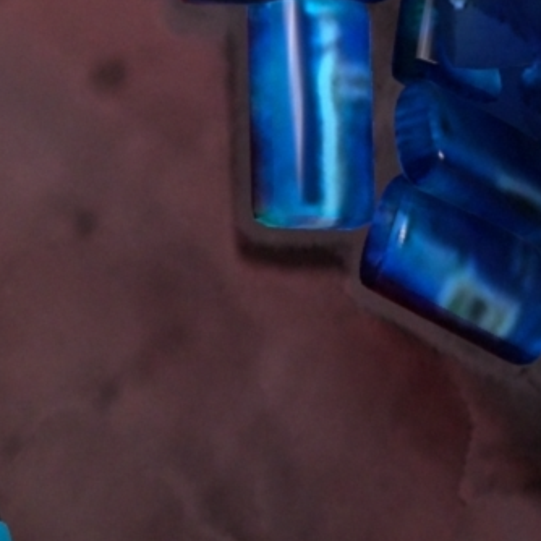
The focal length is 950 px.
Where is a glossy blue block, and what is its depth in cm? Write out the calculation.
Location: (305, 67)
Endpoints: (249, 115), (372, 112)
Span in the image = √((372 − 249)² + (115 − 112)²) = 123 px
True span ≈ 3.5 cm
Distance from the camera = focal length × true span ÷ span in the image = 950 × 3.5 ÷ 123 = 27.0 cm
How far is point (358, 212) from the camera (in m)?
0.256
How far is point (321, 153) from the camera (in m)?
0.251
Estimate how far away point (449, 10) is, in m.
0.265
